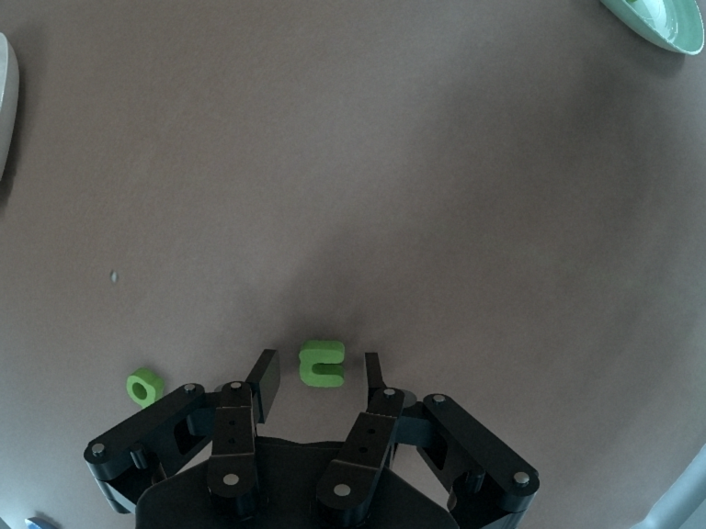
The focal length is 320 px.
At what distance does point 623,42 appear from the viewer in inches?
5.16

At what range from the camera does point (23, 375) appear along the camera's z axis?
0.171 meters

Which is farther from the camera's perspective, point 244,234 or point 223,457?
point 244,234

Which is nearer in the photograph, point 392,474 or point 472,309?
point 392,474

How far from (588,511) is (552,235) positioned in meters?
0.336

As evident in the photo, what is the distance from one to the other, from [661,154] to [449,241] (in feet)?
0.642

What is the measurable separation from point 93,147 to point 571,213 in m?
0.296

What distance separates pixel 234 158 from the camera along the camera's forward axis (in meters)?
0.147

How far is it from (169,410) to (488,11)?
0.253 m

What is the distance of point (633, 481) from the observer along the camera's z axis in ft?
0.667

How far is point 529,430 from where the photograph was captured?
17.7cm

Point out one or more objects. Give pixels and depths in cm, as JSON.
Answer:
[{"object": "green letter", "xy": [141, 378], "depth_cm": 15.5}]

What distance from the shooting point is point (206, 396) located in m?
0.113

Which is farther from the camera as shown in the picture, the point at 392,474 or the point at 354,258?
the point at 354,258

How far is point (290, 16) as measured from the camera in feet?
0.439

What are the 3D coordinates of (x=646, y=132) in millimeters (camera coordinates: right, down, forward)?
(212, -95, 143)

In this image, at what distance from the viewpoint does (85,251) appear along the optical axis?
0.503ft

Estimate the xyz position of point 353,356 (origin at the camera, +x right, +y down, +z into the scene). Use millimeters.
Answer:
(0, 50, 165)
